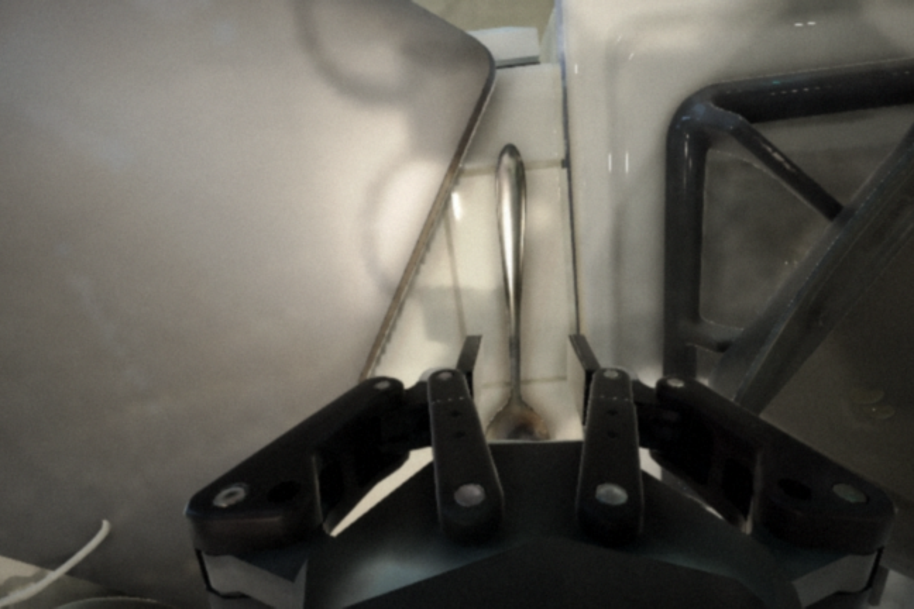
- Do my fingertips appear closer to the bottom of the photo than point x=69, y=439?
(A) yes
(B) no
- (B)
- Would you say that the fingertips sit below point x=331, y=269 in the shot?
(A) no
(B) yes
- (B)
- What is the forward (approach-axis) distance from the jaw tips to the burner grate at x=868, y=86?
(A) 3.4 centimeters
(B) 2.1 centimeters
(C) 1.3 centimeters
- (A)
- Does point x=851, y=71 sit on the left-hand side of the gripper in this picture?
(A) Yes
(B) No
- (B)
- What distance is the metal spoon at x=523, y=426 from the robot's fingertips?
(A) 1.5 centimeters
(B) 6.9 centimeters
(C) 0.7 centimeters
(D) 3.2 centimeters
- (B)
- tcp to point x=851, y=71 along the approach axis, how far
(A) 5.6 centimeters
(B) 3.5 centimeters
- (B)
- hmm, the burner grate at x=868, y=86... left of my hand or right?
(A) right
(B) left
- (A)
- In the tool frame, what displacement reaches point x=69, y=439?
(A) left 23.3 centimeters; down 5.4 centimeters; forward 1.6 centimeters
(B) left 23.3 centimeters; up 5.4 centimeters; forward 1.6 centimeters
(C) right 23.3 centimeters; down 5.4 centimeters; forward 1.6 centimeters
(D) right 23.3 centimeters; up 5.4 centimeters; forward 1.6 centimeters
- (A)
